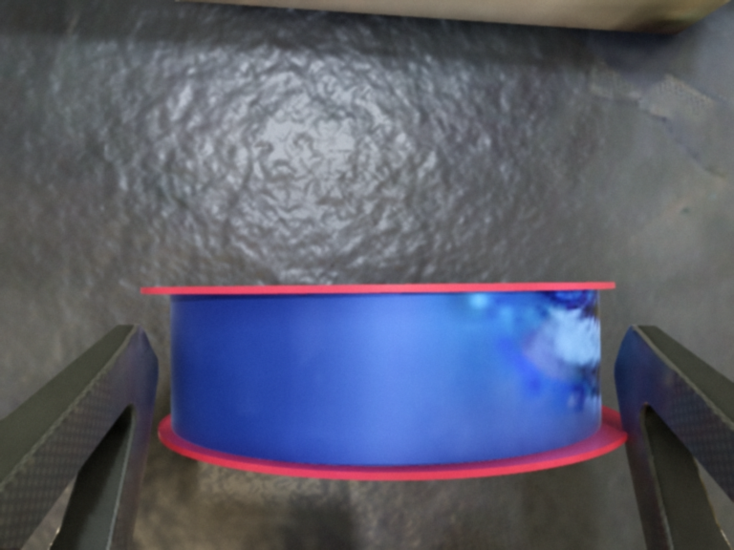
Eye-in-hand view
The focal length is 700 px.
Comparing the surface at (29, 494) and the surface at (310, 415), the smaller distance from the camera belongs to the surface at (29, 494).
As far as I can tell, the surface at (495, 20) is 19.9 centimetres from the camera.
The depth of the surface at (53, 492) is 9.3 centimetres.
Along the camera's viewing axis, the surface at (442, 356) is 10.8 centimetres out.
The surface at (336, 459) lies at roughly 10.8 centimetres from the camera.
distance from the surface at (310, 415) to the surface at (442, 356) is roughly 2.3 centimetres
The camera's distance to the surface at (659, 389) comes out to 11.5 centimetres.
Going straight from the surface at (659, 389) to the surface at (495, 20) covers 12.5 centimetres.
